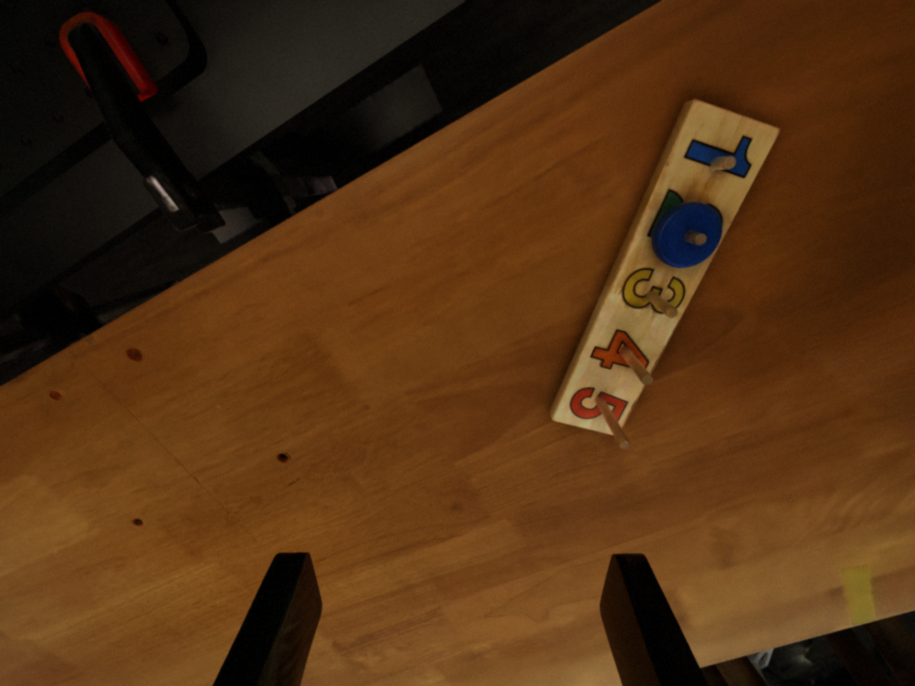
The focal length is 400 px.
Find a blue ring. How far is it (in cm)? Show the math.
Pixel: (671, 240)
Edges: (686, 202), (686, 267)
Size in pixels = 267 - 202 = 65 px
True size ≈ 3.8 cm
Depth = focal length · true size / size in pixels = 400 · 3.8 / 65 = 23.4 cm
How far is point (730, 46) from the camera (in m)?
0.215
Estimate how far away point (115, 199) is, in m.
0.244
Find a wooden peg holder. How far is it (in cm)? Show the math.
Pixel: (625, 320)
Edges: (593, 430), (734, 112)
Size in pixels = √((734 - 593)² + (430 - 112)²) = 348 px
True size ≈ 21.4 cm
Depth = focal length · true size / size in pixels = 400 · 21.4 / 348 = 24.6 cm
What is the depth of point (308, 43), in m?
0.213
